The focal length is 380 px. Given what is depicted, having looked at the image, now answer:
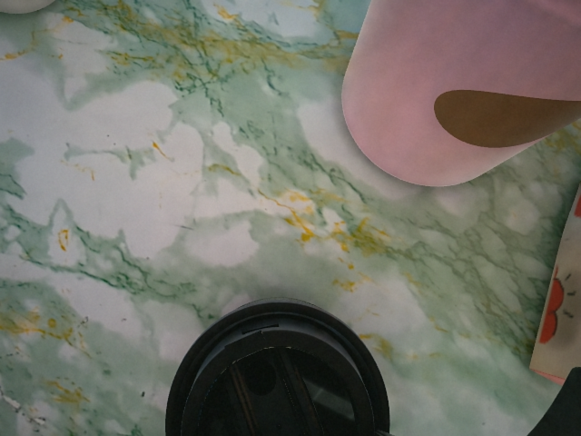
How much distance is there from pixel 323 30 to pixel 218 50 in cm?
6.7

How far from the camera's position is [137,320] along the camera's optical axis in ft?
0.674

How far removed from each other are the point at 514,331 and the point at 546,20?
0.173 metres

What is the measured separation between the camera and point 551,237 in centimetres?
22.2

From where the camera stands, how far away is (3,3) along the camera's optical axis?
0.222 m

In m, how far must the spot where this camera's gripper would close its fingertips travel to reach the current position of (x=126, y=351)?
0.101

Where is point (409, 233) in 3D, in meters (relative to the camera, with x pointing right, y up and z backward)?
(0.068, -0.009, -0.219)

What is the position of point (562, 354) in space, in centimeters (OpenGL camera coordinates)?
(13.2, -6.6, -18.6)

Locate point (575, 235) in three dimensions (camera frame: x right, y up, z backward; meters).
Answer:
(0.154, -0.010, -0.207)

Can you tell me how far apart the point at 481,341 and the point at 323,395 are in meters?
0.114

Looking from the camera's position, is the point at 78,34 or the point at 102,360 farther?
the point at 78,34

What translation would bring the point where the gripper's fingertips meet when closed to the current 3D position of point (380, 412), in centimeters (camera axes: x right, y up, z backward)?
(4.2, 0.8, -0.9)

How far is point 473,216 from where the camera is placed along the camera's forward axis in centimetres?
22.2

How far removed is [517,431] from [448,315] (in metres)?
0.068

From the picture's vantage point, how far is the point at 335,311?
210 millimetres

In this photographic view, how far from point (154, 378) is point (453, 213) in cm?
18.9

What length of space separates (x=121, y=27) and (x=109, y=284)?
156mm

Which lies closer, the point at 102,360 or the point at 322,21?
the point at 102,360

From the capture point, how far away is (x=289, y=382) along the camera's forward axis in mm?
145

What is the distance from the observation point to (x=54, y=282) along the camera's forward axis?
20.7 centimetres

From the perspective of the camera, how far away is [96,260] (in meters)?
0.210

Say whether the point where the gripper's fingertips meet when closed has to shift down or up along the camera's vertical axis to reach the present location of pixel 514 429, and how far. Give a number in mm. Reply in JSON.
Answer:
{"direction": "down", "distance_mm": 26}

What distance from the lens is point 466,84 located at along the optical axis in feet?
0.419

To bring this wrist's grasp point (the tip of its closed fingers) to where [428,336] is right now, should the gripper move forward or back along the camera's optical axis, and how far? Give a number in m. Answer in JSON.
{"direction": "forward", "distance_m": 0.065}

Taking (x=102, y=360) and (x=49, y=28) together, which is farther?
(x=49, y=28)
